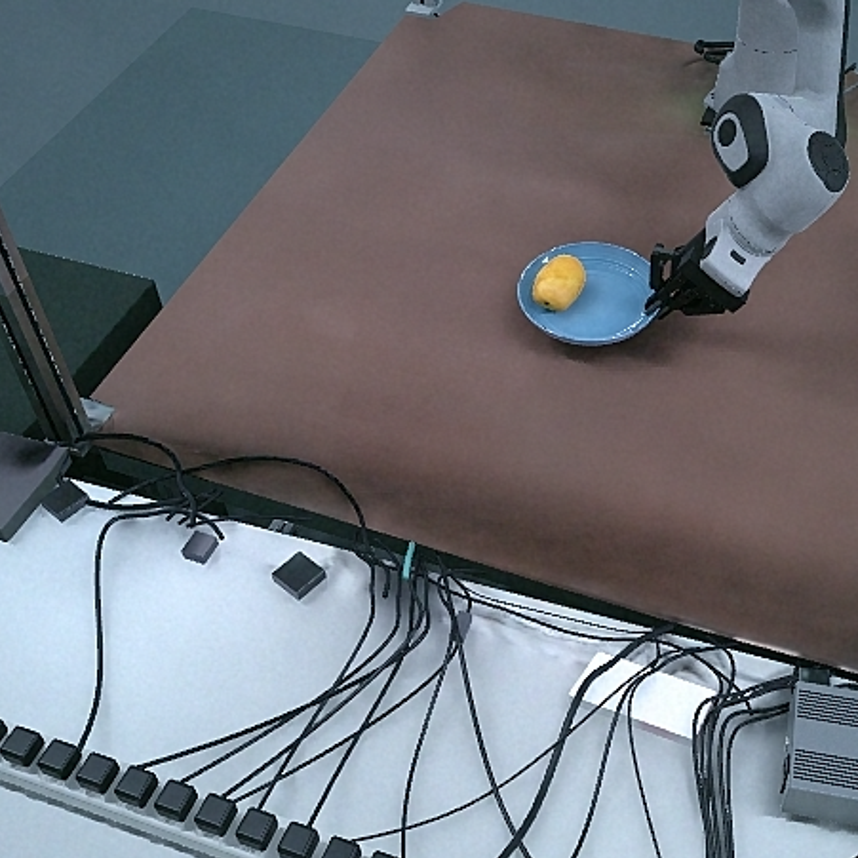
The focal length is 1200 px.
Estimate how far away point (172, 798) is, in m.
1.154
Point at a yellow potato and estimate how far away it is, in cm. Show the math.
Position in the image: (552, 284)
Endpoints: (539, 304), (580, 262)
Span in the image = √((580 − 539)² + (304 − 262)²) = 59 px
Actual span ≈ 8.4 cm
Distance = focal length × actual span ÷ span in the image = 1200 × 8.4 ÷ 59 = 170.8 cm
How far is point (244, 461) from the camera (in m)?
1.499
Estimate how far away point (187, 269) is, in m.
2.896
